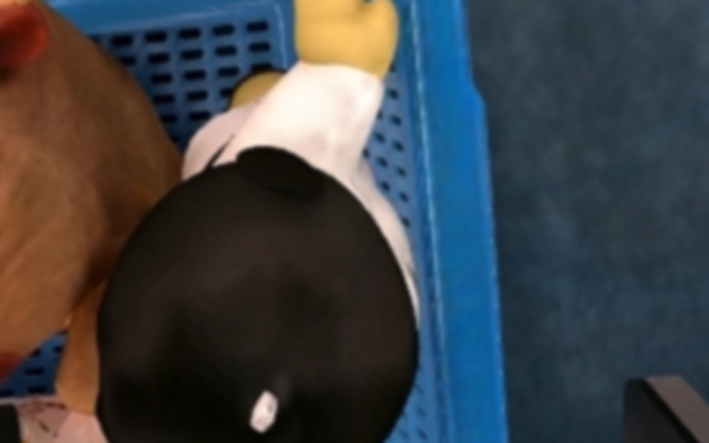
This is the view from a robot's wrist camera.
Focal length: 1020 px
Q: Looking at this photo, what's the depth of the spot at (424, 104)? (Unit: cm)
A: 26.7 centimeters
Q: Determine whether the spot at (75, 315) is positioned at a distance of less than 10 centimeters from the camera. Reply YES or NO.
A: NO
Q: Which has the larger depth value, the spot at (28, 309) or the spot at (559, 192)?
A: the spot at (559, 192)
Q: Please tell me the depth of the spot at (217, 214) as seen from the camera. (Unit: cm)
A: 21.1 centimeters
